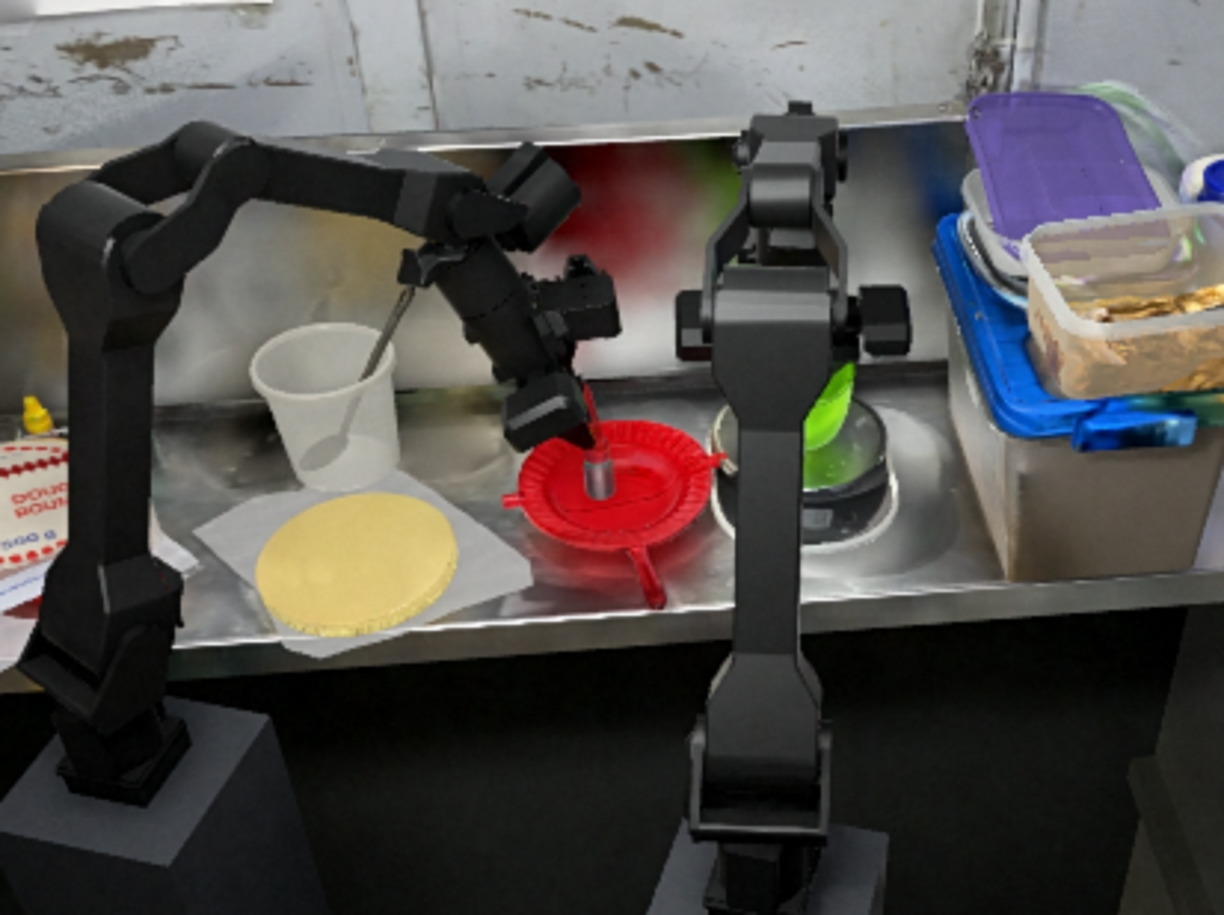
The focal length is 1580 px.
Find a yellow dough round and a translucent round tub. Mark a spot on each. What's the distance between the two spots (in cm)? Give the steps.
Yellow dough round: pixel (404, 537), depth ≈ 128.0 cm
Translucent round tub: pixel (342, 439), depth ≈ 129.6 cm
Offset across the image ≈ 9.7 cm
Depth offset = 129.6 − 128.0 = 1.6 cm
Straight-line distance = √(offset across the image² + depth offset²) = √(9.7² + 1.6²) = 9.8 cm
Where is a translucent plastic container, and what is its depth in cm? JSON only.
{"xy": [1210, 238], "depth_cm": 120.5}
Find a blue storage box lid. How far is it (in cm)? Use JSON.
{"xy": [985, 318], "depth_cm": 123.1}
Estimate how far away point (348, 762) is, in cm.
178.7
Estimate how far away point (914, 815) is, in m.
1.974
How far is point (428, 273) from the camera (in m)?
1.141
